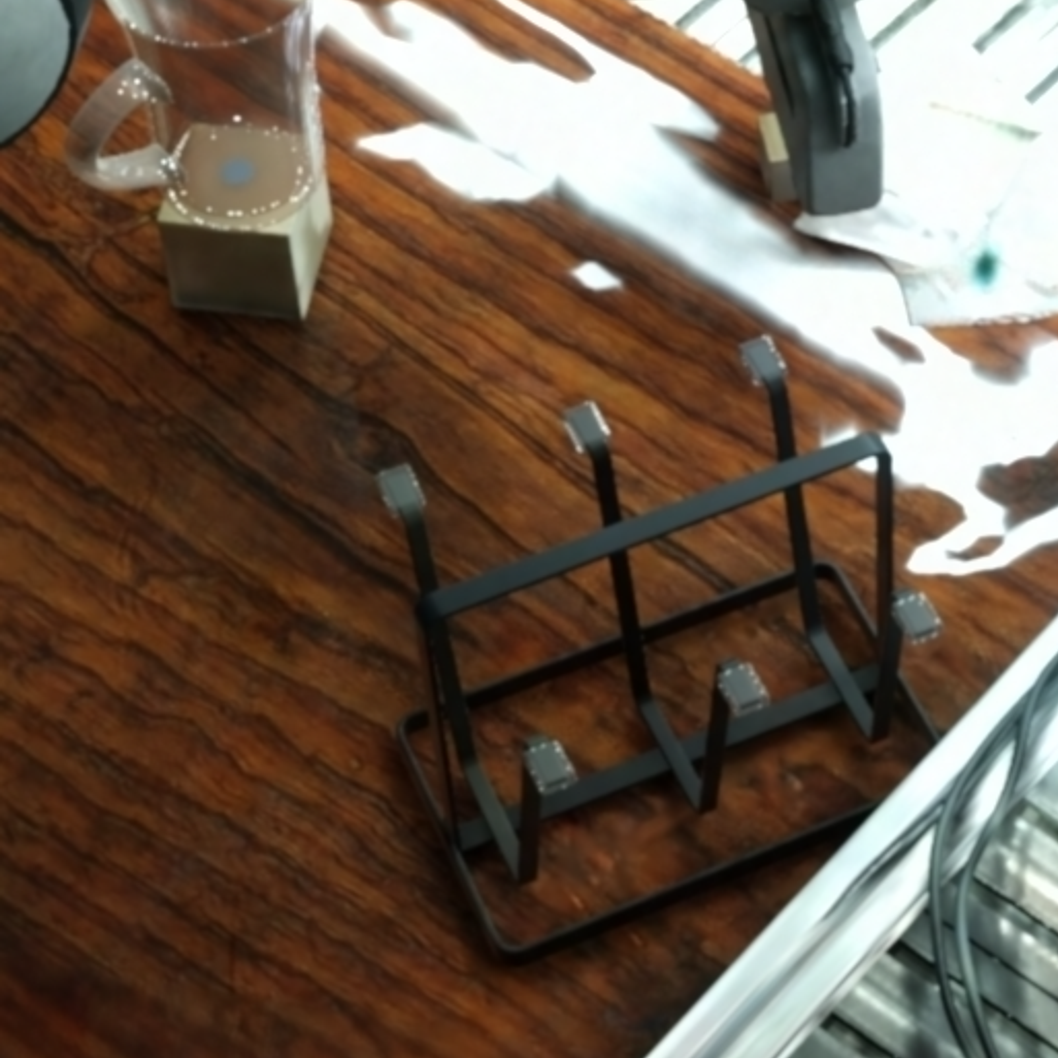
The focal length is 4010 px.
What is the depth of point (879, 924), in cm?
152.3
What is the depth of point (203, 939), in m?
1.586
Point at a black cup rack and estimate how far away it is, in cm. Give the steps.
Position in the image: (739, 685)
Opposite edges: (576, 406), (743, 876)
Apparent size = sqrt((743 - 576)^2 + (876 - 406)^2) = 499 px
Physical size ≈ 20.0 cm
Depth = focal length * physical size / apparent size = 4010 * 20.0 / 499 = 160.7 cm
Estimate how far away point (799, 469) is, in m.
1.547
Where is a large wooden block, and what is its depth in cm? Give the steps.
Position in the image: (236, 262)
Opposite edges: (167, 270), (325, 244)
Apparent size = sqrt((325 - 167)^2 + (270 - 244)^2) = 160 px
Physical size ≈ 7.5 cm
Depth = focal length * physical size / apparent size = 4010 * 7.5 / 160 = 188.0 cm
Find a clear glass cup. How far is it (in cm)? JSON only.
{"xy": [227, 67], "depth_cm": 167.5}
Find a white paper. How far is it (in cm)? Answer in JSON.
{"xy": [1009, 227], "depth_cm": 185.4}
